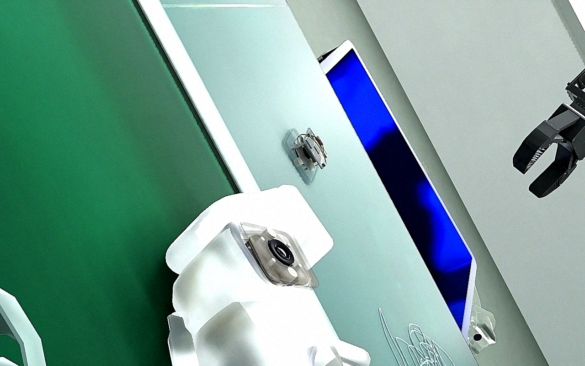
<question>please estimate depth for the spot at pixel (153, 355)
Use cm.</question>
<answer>61 cm</answer>
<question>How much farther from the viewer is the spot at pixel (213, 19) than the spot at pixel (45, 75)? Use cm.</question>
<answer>33 cm</answer>
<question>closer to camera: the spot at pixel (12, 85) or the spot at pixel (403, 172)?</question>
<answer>the spot at pixel (12, 85)</answer>
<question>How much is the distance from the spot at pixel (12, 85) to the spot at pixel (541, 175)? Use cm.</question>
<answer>107 cm</answer>
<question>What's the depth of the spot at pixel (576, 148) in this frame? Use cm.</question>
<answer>145 cm</answer>
